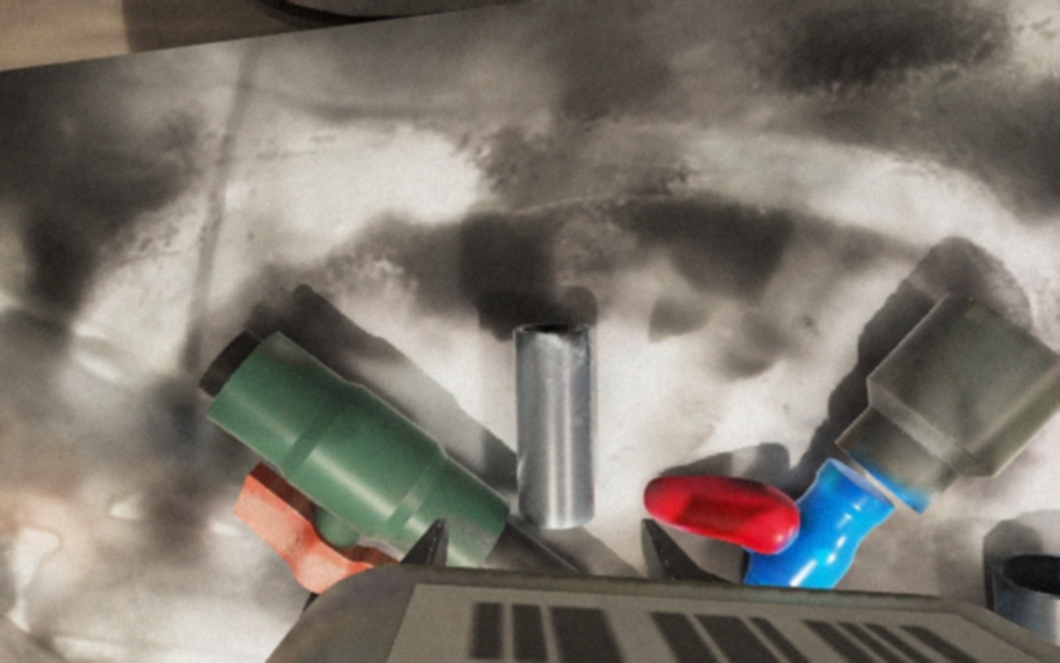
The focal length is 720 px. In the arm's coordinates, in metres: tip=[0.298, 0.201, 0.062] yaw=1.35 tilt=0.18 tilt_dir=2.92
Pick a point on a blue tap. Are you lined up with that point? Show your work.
Blue tap: at (944, 406)
Where the gripper would land: (541, 463)
Offset right in the picture ≈ 0.114 m
Offset up in the picture ≈ 0.022 m
Picture right, in the arm's axes = (cos(yaw), sin(yaw)) = (cos(1.35), sin(1.35)) = (0.219, 0.976)
Picture up, in the arm's axes = (-sin(yaw), cos(yaw)) = (-0.976, 0.219)
Move = offset right × picture right + offset up × picture up = 0.114 × (0.219, 0.976) + 0.022 × (-0.976, 0.219) = (0.003, 0.116) m
New position = tip + move = (0.298, 0.201) + (0.003, 0.116) = (0.301, 0.317) m
Length of the move = √(0.003² + 0.116²) = 0.116 m
Lined up (within 0.02 m)? 0.116 ≥ 0.02, so no
